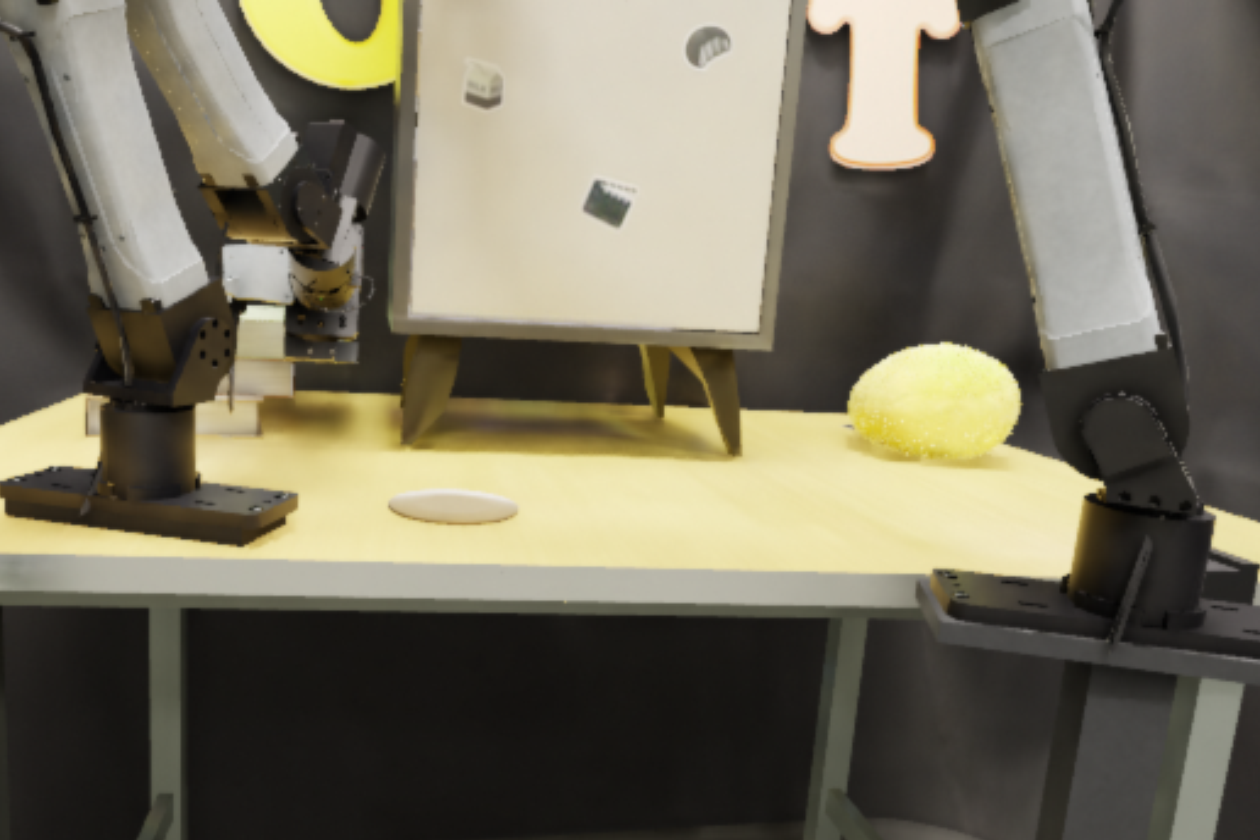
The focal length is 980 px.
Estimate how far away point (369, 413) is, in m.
1.216
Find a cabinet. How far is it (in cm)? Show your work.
Pixel: (501, 208)
Endpoints: (391, 216), (783, 228)
Size in the image = sqrt((783 - 391)^2 + (228 - 216)^2) = 392 px
True size: about 39.7 cm
Distance from the camera = focal length * true size / size in the image = 980 * 39.7 / 392 = 99.2 cm
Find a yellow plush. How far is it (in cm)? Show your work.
Pixel: (953, 401)
Endpoints: (934, 344), (934, 458)
Size in the image = 458 - 344 = 114 px
True size: about 12.9 cm
Distance from the camera = focal length * true size / size in the image = 980 * 12.9 / 114 = 110.9 cm
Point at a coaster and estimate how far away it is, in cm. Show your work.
Pixel: (416, 506)
Endpoints: (388, 506), (517, 506)
Size in the image = 517 - 388 = 129 px
True size: about 10.1 cm
Distance from the camera = focal length * true size / size in the image = 980 * 10.1 / 129 = 76.7 cm
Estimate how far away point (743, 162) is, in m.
0.982
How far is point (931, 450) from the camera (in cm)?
109.3
